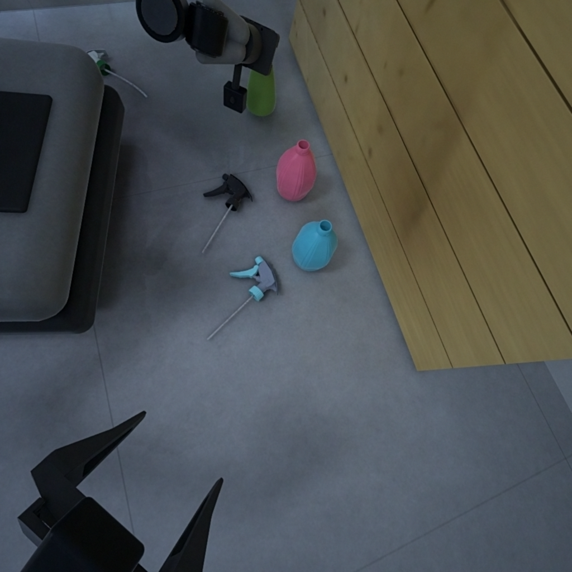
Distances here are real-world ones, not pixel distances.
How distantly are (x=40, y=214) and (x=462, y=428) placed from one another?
2.657 feet

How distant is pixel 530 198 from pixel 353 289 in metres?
0.359

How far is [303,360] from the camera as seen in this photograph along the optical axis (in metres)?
0.610

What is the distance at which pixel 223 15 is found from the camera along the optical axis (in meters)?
0.460

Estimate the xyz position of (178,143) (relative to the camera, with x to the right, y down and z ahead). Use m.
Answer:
(-0.249, -0.330, 0.715)

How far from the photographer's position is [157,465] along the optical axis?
1.726ft

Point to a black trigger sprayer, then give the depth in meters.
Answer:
[241, 189], 0.677 meters

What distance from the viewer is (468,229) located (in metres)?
0.439

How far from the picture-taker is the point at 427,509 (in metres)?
0.563

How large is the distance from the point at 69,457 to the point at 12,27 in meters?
1.048

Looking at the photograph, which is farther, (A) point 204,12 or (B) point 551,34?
(A) point 204,12

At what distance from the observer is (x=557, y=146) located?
0.320 metres

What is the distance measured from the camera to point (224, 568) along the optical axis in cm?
49.7

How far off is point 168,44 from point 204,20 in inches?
18.50

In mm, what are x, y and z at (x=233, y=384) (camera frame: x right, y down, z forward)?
(-99, 184, 580)

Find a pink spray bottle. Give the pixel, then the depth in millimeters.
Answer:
[303, 175], 620 millimeters

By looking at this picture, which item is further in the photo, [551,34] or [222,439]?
[222,439]

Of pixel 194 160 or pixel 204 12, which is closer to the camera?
pixel 204 12

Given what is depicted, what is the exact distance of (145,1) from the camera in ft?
1.332

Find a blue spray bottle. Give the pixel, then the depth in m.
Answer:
(314, 253), 0.575 m
